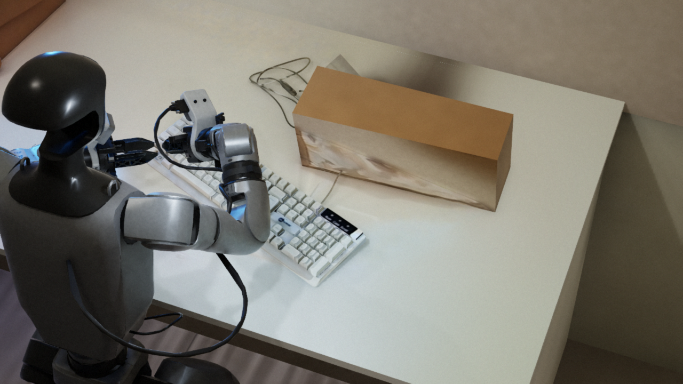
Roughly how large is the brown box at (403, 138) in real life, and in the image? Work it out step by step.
Real size ≈ 37.9 cm
Edges: (292, 111), (510, 165)
Size in the image = √((510 − 292)² + (165 − 111)²) = 225 px
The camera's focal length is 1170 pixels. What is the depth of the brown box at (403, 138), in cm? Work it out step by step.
Distance = focal length × real size / size in the image = 1170 × 37.9 / 225 = 197.1 cm
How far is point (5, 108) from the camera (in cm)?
152.6
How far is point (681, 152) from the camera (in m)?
2.232
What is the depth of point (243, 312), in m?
1.702
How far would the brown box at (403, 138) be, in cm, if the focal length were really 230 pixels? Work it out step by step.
Distance = focal length × real size / size in the image = 230 × 37.9 / 225 = 38.7 cm
